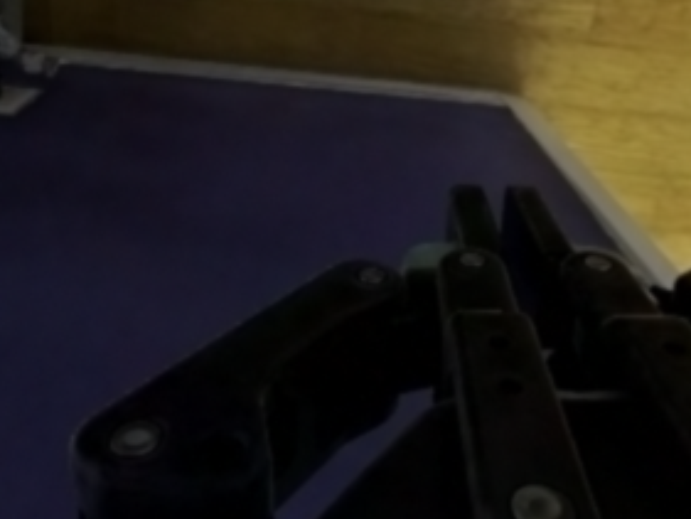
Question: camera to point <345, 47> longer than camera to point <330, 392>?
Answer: yes

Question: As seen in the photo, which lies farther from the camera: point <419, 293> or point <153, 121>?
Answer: point <153, 121>

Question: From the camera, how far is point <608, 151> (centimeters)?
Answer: about 149.0 cm

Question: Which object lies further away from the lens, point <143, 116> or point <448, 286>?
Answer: point <143, 116>

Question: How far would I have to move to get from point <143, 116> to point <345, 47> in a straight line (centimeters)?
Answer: about 46.9 cm

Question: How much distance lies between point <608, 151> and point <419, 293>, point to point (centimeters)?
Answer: about 150.2 cm

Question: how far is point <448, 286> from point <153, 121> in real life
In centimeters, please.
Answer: about 102.2 cm

